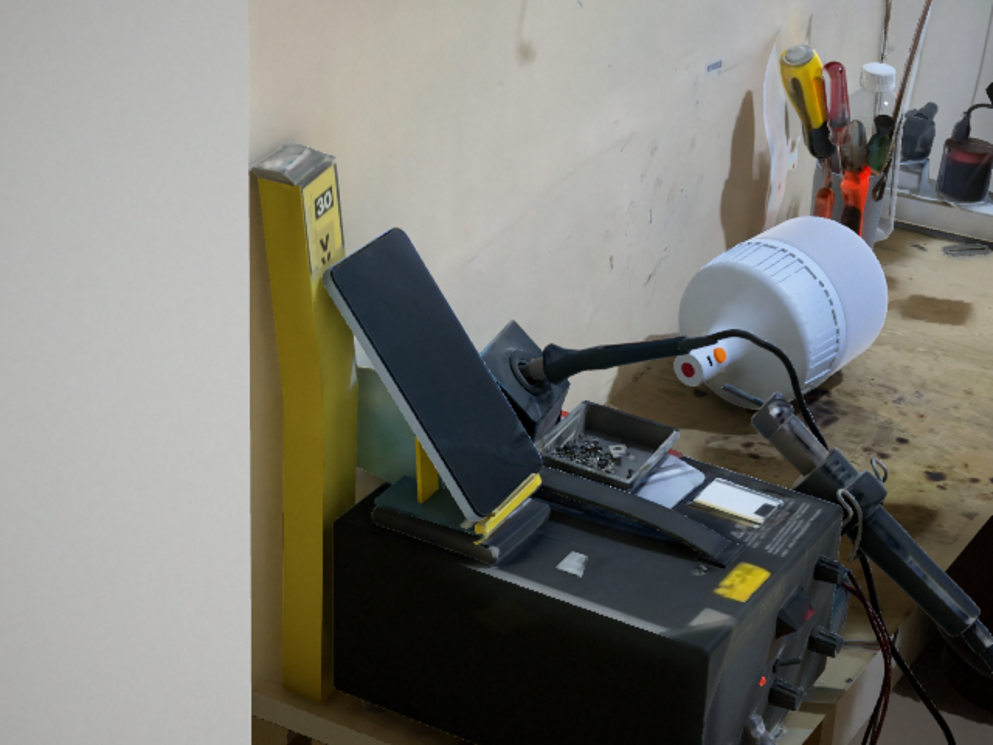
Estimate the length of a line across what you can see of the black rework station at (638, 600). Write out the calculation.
Real size ≈ 31.2 cm
Endpoints: (333, 600), (833, 600)
Size in pixels = 833 - 333 = 500 px
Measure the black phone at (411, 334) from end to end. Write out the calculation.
Real size ≈ 17.3 cm
Endpoints: (358, 248), (509, 494)
Size in pixels = sqrt((509 - 358)^2 + (494 - 248)^2) = 289 px
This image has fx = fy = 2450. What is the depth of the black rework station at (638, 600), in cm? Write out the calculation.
Depth = focal length * real size / size in pixels = 2450 * 31.2 / 500 = 152.9 cm
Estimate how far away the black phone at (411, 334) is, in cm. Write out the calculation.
Depth = focal length * real size / size in pixels = 2450 * 17.3 / 289 = 146.7 cm
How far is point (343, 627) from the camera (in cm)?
152.2
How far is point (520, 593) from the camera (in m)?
1.434
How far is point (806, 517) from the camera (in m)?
1.518
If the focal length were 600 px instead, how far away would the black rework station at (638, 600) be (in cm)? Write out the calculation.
Depth = focal length * real size / size in pixels = 600 * 31.2 / 500 = 37.4 cm
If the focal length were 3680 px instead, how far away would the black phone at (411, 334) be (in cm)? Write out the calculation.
Depth = focal length * real size / size in pixels = 3680 * 17.3 / 289 = 220.3 cm
